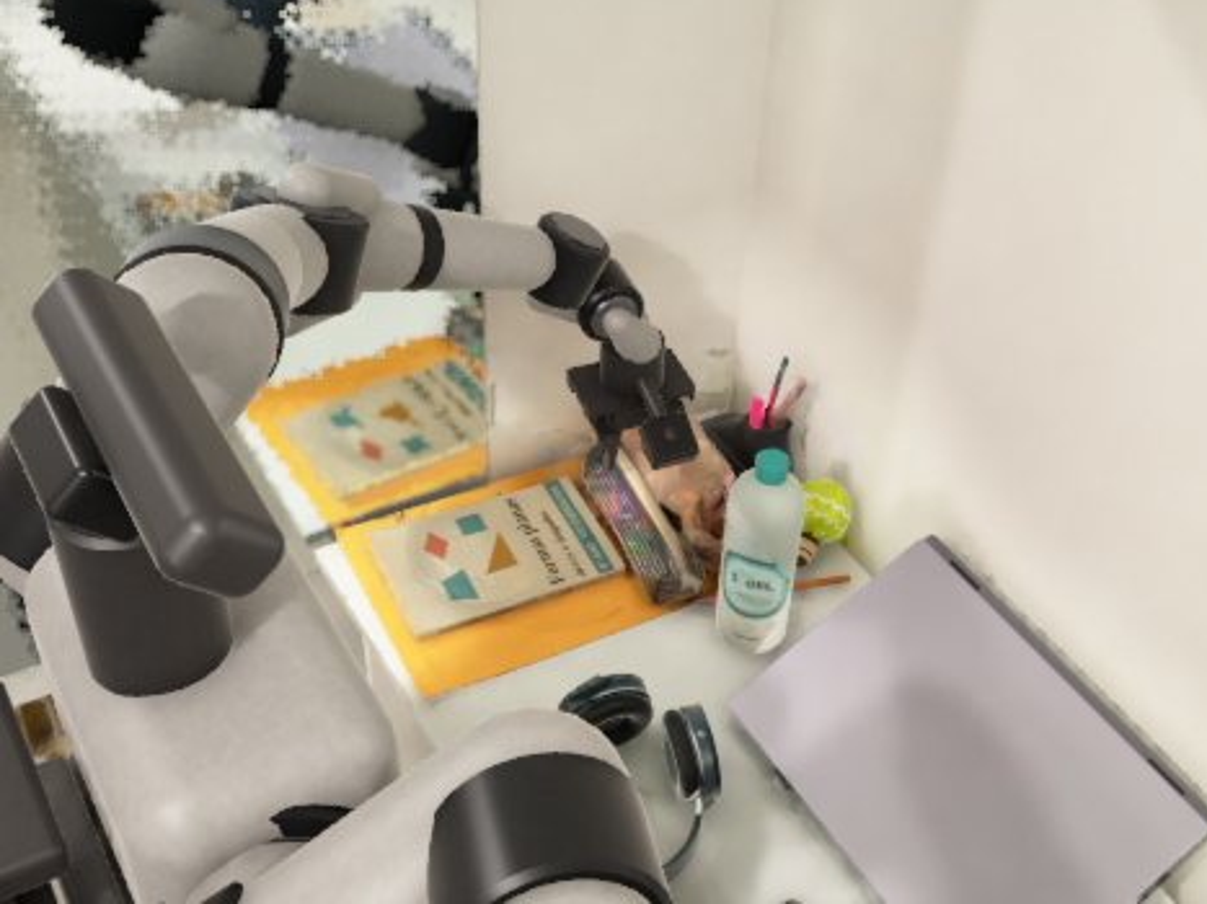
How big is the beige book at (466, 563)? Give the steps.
Actual size ~ 20.5 cm
Edges: (390, 588), (597, 521)
Apparent size = sqrt((597 - 390)**2 + (588 - 521)**2) = 218 px
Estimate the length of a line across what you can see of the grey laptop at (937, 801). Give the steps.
Actual size ~ 23.9 cm
Edges: (863, 876), (1071, 669)
Apparent size = sqrt((1071 - 863)**2 + (876 - 669)**2) = 293 px
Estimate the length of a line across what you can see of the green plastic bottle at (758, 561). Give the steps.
Actual size ~ 6.6 cm
Edges: (721, 557), (795, 566)
Apparent size = sqrt((795 - 721)**2 + (566 - 557)**2) = 75 px
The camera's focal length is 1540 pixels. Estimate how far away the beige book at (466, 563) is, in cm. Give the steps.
Distance from the camera = focal length * actual size / apparent size = 1540 * 20.5 / 218 = 144.8 cm
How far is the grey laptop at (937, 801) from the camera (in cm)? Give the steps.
Distance from the camera = focal length * actual size / apparent size = 1540 * 23.9 / 293 = 125.6 cm
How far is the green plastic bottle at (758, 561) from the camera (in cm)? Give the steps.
Distance from the camera = focal length * actual size / apparent size = 1540 * 6.6 / 75 = 135.5 cm
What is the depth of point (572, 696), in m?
1.255
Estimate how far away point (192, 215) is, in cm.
117.5
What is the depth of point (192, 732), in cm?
63.8
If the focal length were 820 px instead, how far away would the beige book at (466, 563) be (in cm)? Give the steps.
Distance from the camera = focal length * actual size / apparent size = 820 * 20.5 / 218 = 77.1 cm
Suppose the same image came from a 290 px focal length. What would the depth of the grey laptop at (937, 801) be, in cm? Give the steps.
Distance from the camera = focal length * actual size / apparent size = 290 * 23.9 / 293 = 23.7 cm
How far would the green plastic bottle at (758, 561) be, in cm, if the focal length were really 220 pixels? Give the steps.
Distance from the camera = focal length * actual size / apparent size = 220 * 6.6 / 75 = 19.4 cm
